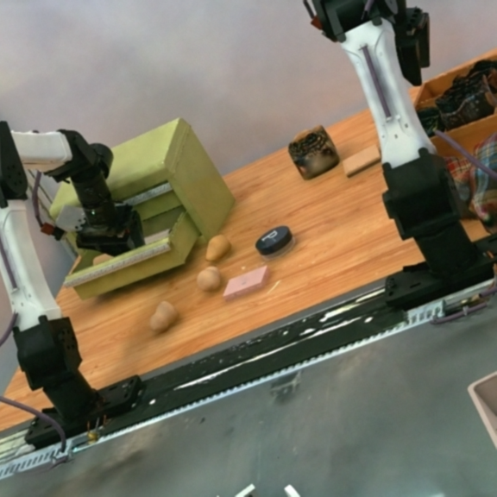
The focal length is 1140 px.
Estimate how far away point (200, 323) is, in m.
1.830
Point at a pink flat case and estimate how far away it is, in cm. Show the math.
Position in the image: (233, 291)
Edge pixels: (224, 292), (269, 275)
Size in pixels = sqrt((269 - 224)^2 + (292 - 275)^2) = 48 px
True size: about 7.8 cm
Distance = focal length * true size / size in pixels = 1140 * 7.8 / 48 = 185.2 cm
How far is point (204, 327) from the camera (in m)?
1.809
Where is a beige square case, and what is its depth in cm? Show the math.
Position in the image: (358, 160)
Edge pixels: (344, 170), (379, 152)
Size in pixels = sqrt((379 - 344)^2 + (170 - 152)^2) = 39 px
True size: about 6.9 cm
Distance = focal length * true size / size in pixels = 1140 * 6.9 / 39 = 201.7 cm
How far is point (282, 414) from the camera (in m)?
1.451
